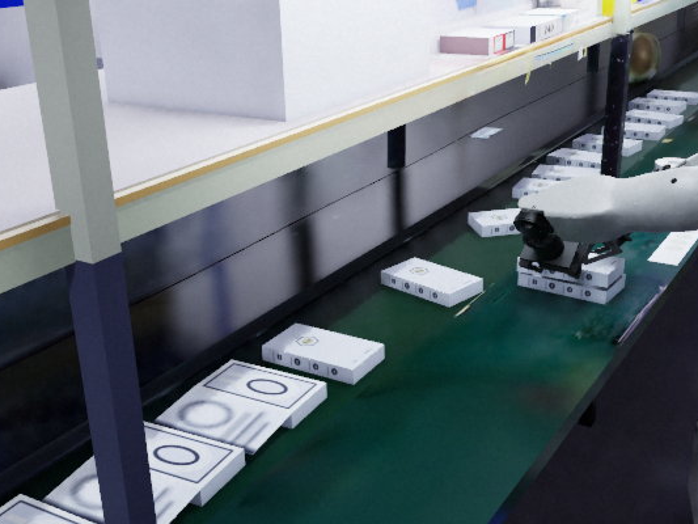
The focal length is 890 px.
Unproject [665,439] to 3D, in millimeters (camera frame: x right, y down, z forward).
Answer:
(934, 523, 2643)

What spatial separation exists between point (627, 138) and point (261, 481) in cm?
221.9

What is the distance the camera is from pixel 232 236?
7.326 ft

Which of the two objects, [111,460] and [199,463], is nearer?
[111,460]

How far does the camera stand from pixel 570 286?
5.975ft

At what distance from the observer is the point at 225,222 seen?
2340mm

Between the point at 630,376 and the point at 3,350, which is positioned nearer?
the point at 3,350

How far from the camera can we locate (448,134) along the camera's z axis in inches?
125.19

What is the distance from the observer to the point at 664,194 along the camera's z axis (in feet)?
4.752

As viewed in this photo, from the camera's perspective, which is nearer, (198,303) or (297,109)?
(297,109)

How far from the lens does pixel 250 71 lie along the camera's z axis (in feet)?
4.088

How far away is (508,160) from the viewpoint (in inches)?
111.72

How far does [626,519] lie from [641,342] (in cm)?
105.2

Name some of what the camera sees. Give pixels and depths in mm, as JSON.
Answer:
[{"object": "white box", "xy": [578, 292], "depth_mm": 1816}, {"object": "black post", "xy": [616, 66], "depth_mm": 2322}]

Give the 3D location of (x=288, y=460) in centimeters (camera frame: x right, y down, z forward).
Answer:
(-8.8, 29.1, 131.1)

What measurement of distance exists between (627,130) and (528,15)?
1124 millimetres

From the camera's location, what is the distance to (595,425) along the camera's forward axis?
8.944ft

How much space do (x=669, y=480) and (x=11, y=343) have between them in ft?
5.768
